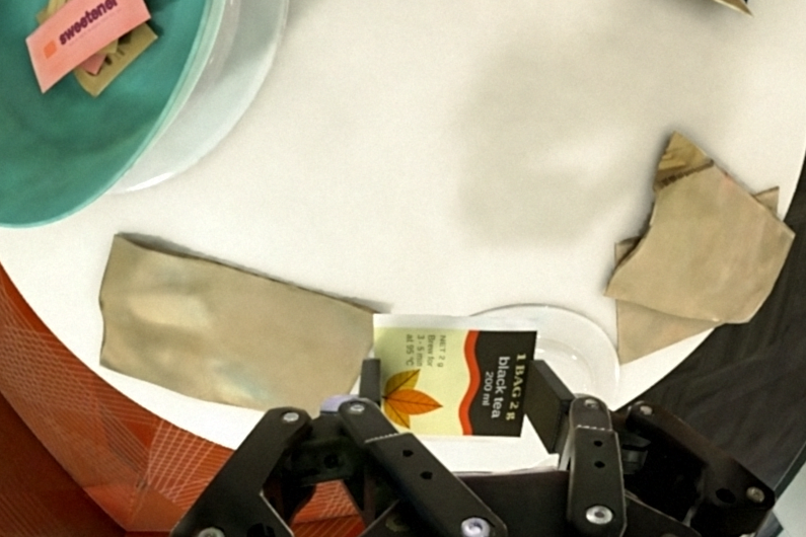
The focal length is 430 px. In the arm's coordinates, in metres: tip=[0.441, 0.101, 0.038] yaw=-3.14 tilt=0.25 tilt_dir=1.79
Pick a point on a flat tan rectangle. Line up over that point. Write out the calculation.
Flat tan rectangle: pixel (200, 338)
Spot straight below the gripper: (423, 285)
Error right in the picture ≈ -0.130 m
Error up in the picture ≈ -0.028 m
Picture right, in the arm's axes = (cos(yaw), sin(yaw)) = (cos(-3.14), sin(-3.14)) = (-1.000, -0.002)
Picture up, in the arm's axes = (-sin(yaw), cos(yaw)) = (0.002, -1.000)
Move = error right × picture right + error up × picture up = -0.130 × (-1.000, -0.002) + (-0.028) × (0.002, -1.000) = (0.130, 0.028) m
Goal = tip + move = (0.441, 0.101) + (0.130, 0.028) = (0.571, 0.129) m
Distance to move = √(0.130² + 0.028²) = 0.133 m
Lined up to begin with (within 0.02 m)? 0.133 ≥ 0.02, so no
